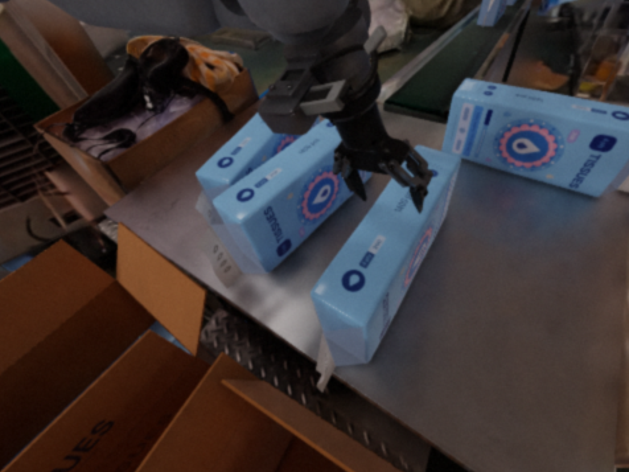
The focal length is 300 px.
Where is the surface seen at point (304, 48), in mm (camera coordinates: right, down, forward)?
(-7, -160, 243)

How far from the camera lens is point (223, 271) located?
0.567m

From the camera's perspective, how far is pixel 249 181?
525 mm

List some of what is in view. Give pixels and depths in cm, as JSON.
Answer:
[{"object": "light blue tissue pack", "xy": [381, 286], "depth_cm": 37.4}, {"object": "open cardboard box", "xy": [106, 173], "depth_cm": 81.0}, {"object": "black accessory", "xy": [167, 65], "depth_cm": 84.8}]

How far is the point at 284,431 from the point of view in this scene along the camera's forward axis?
2.160ft

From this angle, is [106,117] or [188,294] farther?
[106,117]

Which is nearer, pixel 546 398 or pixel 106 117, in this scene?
pixel 546 398

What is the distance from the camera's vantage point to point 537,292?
49.2 centimetres

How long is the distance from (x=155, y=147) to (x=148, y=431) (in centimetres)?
64.7

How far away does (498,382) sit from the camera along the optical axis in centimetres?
43.3

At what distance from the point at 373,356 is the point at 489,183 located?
0.463 metres

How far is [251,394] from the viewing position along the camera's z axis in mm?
374

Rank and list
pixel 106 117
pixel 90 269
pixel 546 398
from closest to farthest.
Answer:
pixel 546 398
pixel 90 269
pixel 106 117

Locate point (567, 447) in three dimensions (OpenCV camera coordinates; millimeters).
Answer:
(324, 265, 380)

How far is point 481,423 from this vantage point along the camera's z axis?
0.411 m

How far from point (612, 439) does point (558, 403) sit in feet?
0.204

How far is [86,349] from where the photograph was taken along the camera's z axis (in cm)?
66.6

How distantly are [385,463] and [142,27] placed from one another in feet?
1.742
